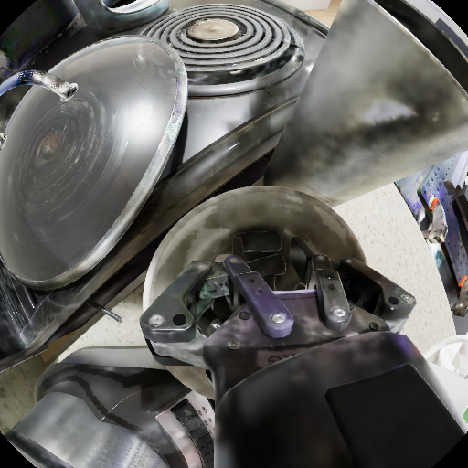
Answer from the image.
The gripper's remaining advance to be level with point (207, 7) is 13.3 centimeters.
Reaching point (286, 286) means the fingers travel 2.6 centimeters to the right, 4.8 centimeters down and 0.7 centimeters forward.
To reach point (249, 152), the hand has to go left.
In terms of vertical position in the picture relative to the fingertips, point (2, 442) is further down.
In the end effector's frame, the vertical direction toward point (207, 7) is up.
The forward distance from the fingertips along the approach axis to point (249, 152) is 1.5 centimeters.
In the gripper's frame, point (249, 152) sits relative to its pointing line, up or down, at 7.5 centimeters up.
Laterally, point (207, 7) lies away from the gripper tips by 6.1 centimeters to the left.
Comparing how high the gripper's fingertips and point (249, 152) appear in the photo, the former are lower.
